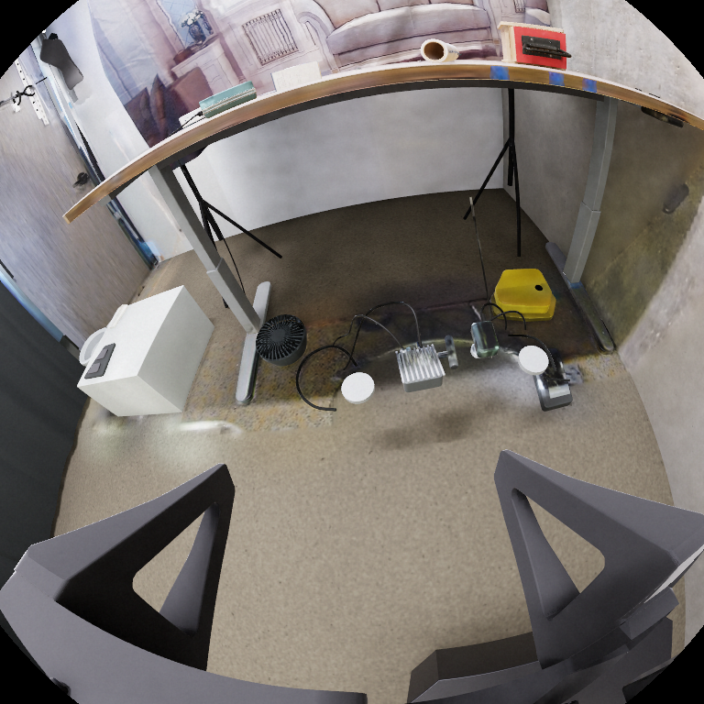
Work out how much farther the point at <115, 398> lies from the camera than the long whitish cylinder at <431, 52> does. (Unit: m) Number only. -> 0.685
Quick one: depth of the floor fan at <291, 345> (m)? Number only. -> 1.135
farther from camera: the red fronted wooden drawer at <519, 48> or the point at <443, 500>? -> point at <443, 500>
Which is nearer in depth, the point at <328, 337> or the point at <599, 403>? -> point at <599, 403>
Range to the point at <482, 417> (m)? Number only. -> 0.866
